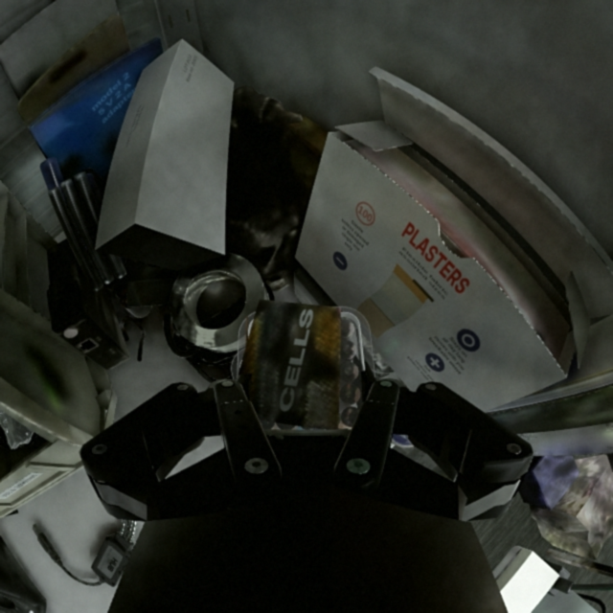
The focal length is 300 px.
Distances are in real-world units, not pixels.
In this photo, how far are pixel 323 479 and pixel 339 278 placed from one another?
0.422 ft

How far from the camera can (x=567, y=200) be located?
86 mm

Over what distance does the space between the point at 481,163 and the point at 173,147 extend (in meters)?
0.15

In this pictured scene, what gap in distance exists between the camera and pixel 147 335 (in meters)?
0.24

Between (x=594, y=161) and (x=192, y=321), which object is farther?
(x=192, y=321)

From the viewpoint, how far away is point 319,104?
7.00 inches

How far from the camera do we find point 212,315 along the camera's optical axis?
0.640 feet

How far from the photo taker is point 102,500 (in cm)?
6.6

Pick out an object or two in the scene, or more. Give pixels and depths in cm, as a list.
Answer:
- dark cylinders (65, 193): 13.8 cm

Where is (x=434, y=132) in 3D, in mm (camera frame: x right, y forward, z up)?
(59, 114, 81)

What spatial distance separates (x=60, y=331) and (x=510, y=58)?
0.901 feet

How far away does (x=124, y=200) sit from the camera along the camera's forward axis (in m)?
0.12

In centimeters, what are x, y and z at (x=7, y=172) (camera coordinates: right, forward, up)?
(-31.8, 18.1, 14.2)

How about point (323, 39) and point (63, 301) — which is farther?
point (63, 301)

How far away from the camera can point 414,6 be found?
0.257 ft

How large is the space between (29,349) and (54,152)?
0.15 metres

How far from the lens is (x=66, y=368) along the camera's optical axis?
0.18 metres

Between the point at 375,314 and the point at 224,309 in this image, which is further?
the point at 224,309
